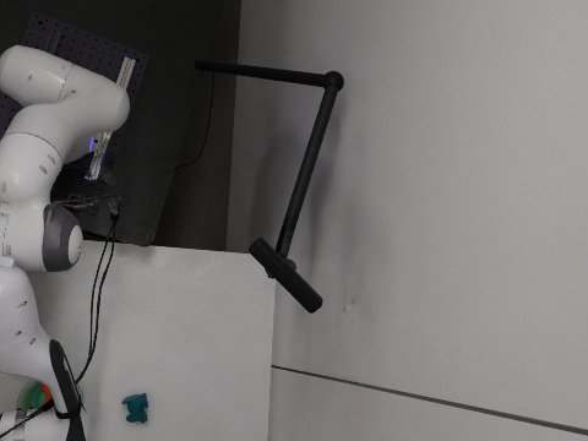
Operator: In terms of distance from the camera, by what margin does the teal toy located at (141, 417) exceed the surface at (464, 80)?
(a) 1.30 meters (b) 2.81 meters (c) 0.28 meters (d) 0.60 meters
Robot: d
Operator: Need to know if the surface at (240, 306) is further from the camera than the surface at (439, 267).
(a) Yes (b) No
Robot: a
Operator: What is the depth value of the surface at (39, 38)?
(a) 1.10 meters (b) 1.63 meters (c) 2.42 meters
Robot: b
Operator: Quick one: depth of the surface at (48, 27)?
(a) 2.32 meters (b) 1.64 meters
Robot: b
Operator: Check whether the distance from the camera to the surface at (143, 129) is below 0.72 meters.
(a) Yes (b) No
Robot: b
